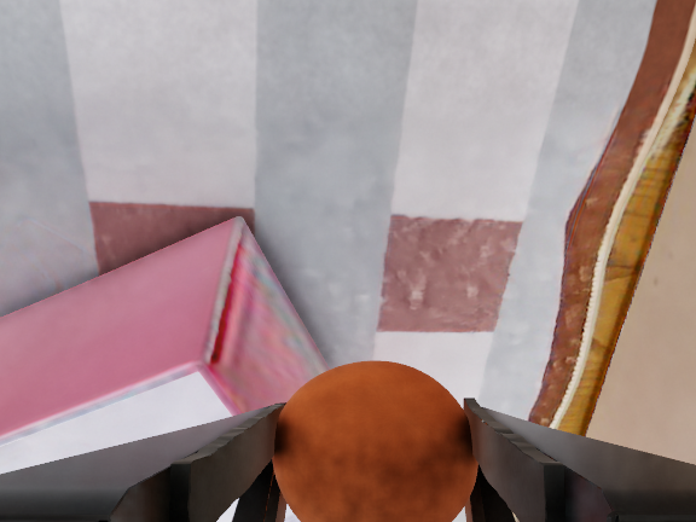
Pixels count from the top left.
the spot at (682, 358) depth value ... 270 mm
far object the spot at (633, 250) vs the spot at (201, 239) ... the spot at (633, 250)
depth of the spot at (179, 293) ... 221 mm
farther from camera (the spot at (100, 372) vs the spot at (636, 347)) ... the spot at (636, 347)
distance between the spot at (179, 293) and the spot at (100, 372) ... 41 mm
